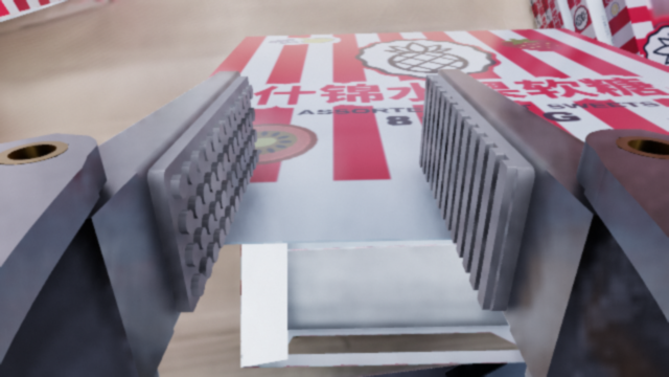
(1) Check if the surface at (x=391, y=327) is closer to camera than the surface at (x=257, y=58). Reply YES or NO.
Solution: NO
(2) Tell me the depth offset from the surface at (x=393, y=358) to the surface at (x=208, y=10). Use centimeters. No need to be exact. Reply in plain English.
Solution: About 17cm.
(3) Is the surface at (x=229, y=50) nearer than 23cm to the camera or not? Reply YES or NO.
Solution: NO
